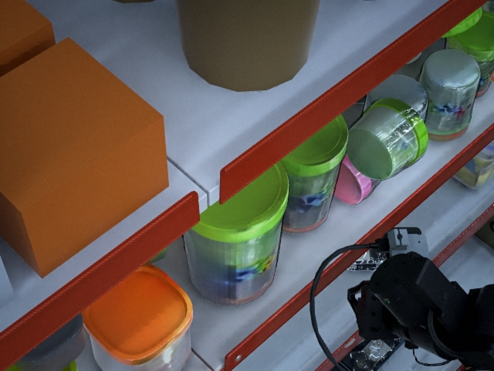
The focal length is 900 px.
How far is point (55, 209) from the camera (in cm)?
66.9
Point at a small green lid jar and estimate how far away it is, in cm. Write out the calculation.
Position in the image: (390, 152)
Edge pixels: (358, 171), (415, 110)
Span in the image = √((415 - 358)² + (171 - 110)²) = 83 px
Physical span ≈ 10.4 cm
Distance = focal length · physical span / span in the image = 900 · 10.4 / 83 = 112.8 cm
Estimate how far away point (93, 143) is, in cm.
68.1
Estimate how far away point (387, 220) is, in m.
1.18
